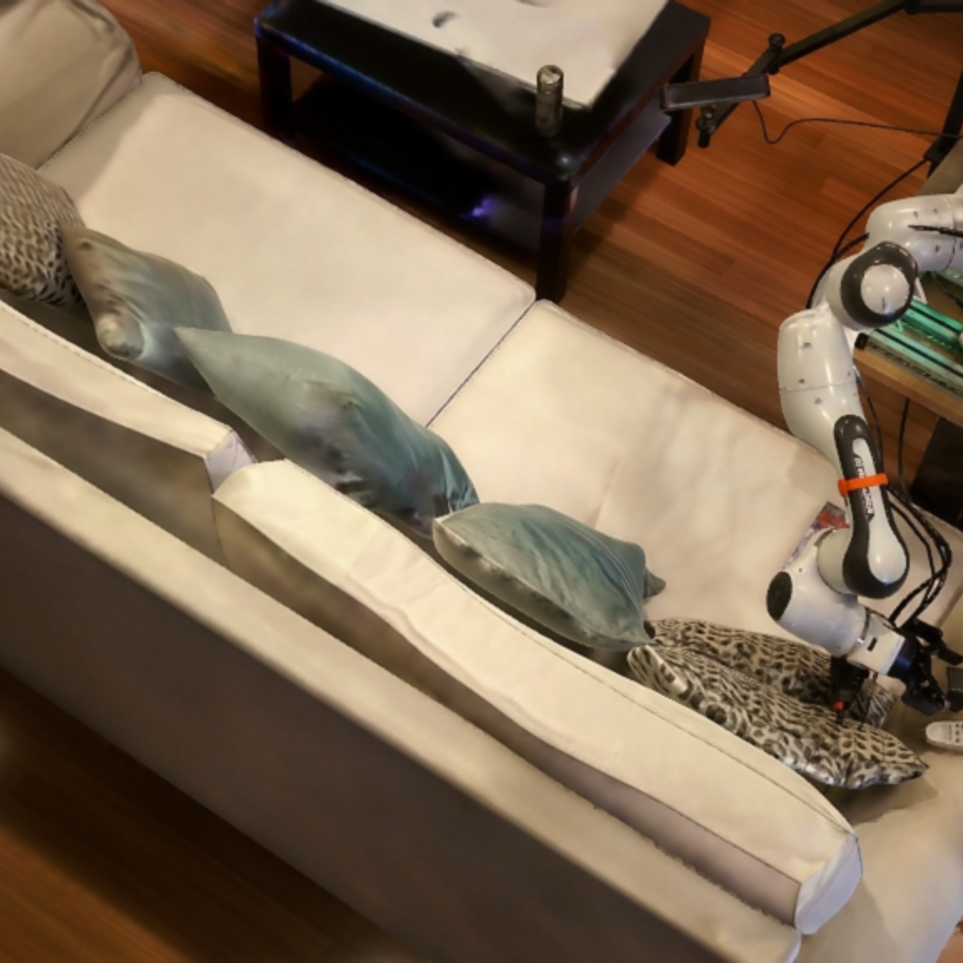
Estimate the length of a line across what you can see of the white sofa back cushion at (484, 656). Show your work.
Physical size ≈ 106.3 cm
Opposite edges: (217, 489), (854, 887)
Size in pixels = √((854 − 217)² + (887 − 489)²) = 751 px
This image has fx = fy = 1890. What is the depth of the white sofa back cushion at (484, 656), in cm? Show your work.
Depth = focal length × physical size ÷ size in pixels = 1890 × 106.3 ÷ 751 = 267.5 cm
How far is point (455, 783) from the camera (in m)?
2.627
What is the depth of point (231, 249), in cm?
353.8
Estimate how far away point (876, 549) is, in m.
2.647
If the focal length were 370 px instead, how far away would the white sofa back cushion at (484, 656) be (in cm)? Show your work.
Depth = focal length × physical size ÷ size in pixels = 370 × 106.3 ÷ 751 = 52.4 cm
